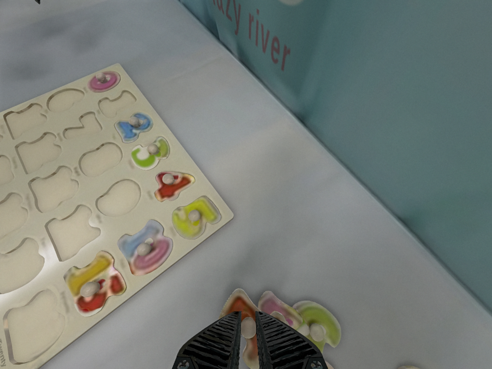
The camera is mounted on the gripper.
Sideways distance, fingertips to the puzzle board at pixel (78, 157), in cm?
left by 19.6
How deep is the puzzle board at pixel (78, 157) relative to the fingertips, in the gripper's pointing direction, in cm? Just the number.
6.8
